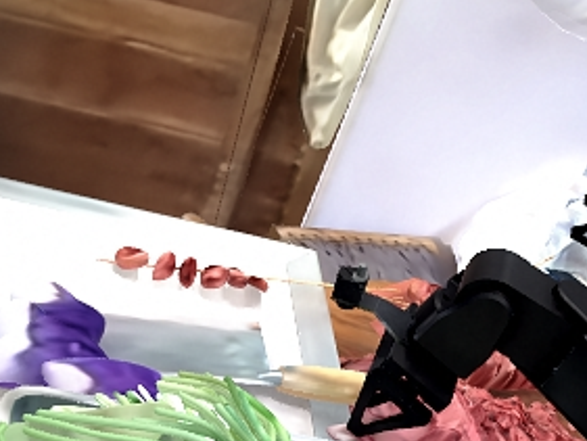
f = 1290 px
<question>So how far is point column 358, row 335 from point column 544, row 356 in cm?</question>
<answer>about 55.8 cm</answer>
<question>How far is point column 420, row 354 located from point column 550, row 304 in cm?</question>
<answer>about 11.6 cm</answer>
<question>In this picture, how far from the camera is point column 358, row 335 in cm?</question>
<answer>about 161.5 cm</answer>
